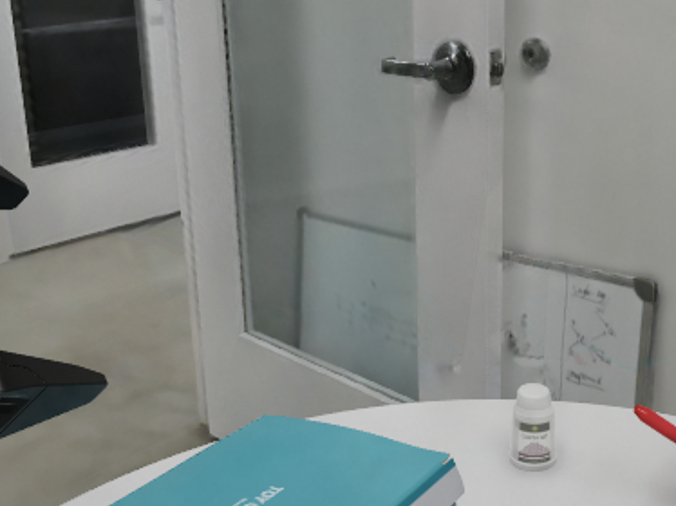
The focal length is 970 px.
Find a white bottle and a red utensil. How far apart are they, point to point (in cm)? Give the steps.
White bottle: pixel (535, 414), depth ≈ 87.0 cm
Red utensil: pixel (658, 425), depth ≈ 79.1 cm
Difference across the image ≈ 9.4 cm
Depth difference = 87.0 − 79.1 = 7.9 cm
Straight-line distance = √(difference across the image² + depth difference²) = √(9.4² + 7.9²) = 12.3 cm
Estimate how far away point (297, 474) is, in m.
0.551
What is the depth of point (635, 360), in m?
1.766
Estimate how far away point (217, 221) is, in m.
2.198
